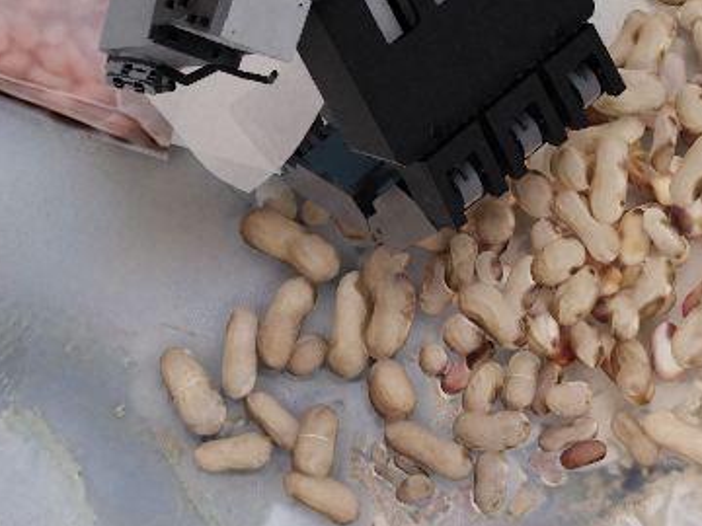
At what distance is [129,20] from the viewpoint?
102.2 centimetres

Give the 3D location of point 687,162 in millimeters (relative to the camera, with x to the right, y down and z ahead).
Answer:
(136, -41, 1156)

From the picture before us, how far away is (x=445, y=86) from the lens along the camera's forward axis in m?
1.031

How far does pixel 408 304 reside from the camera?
44.84 inches

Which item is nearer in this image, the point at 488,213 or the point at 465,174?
the point at 465,174

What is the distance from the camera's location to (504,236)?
3.744 ft

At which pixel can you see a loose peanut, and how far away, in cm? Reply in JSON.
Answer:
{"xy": [328, 497], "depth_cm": 112.1}

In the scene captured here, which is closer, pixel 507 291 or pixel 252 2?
pixel 252 2

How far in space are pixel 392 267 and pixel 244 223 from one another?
6.4 cm

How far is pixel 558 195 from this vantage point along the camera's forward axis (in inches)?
44.80

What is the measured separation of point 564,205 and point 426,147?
11.9cm

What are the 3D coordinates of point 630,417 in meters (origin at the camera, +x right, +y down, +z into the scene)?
(0.111, 0.062, 1.136)

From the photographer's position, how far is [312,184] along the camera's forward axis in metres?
1.125

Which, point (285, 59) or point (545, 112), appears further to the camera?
point (545, 112)

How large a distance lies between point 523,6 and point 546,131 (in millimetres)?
48

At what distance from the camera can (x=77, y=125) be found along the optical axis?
46.72 inches

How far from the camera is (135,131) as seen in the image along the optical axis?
3.870 ft

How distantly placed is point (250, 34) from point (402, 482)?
239 mm
